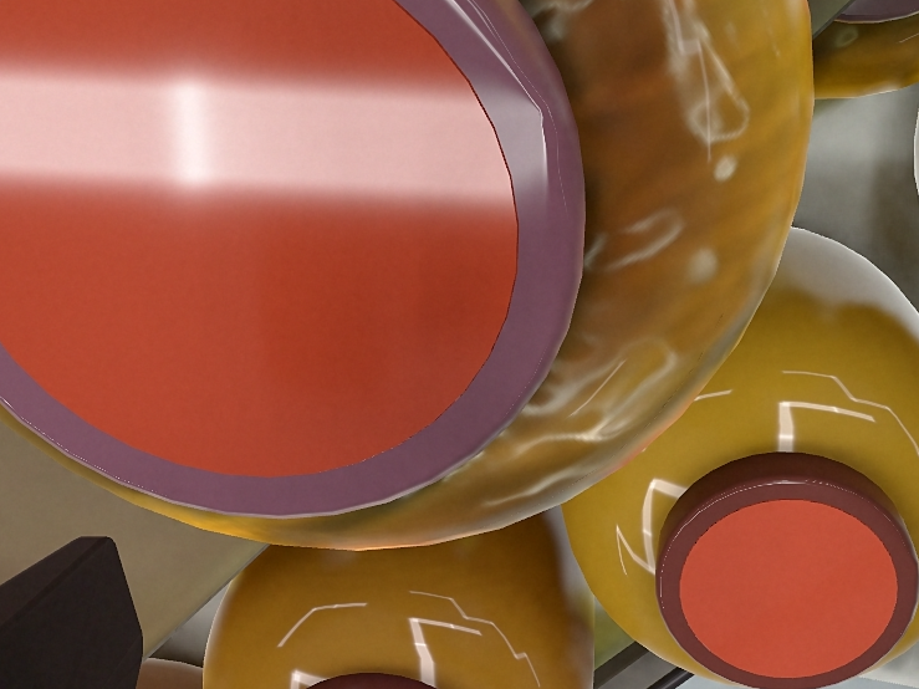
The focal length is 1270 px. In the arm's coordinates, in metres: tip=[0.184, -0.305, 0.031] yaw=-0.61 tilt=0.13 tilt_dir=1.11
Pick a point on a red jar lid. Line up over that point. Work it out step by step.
Red jar lid: pixel (729, 583)
Going straight down, the gripper lands at: (624, 350)
Offset right in the image ≈ 0.026 m
Offset up in the image ≈ -0.135 m
Image right, in the arm's axes = (cos(yaw), sin(yaw)) = (cos(-0.61), sin(-0.61)) = (0.820, -0.573)
Image up, in the arm's axes = (-sin(yaw), cos(yaw)) = (0.573, 0.820)
Move = offset right · image right + offset up · image up = 0.026 · (0.820, -0.573) + (-0.135) · (0.573, 0.820) = (-0.056, -0.126) m
Goal = tip + move = (0.184, -0.305) + (-0.056, -0.126) = (0.128, -0.431) m
Distance to move = √((-0.056)² + (-0.126)²) = 0.138 m
Lined up to begin with (within 0.02 m)? 0.138 ≥ 0.02, so no
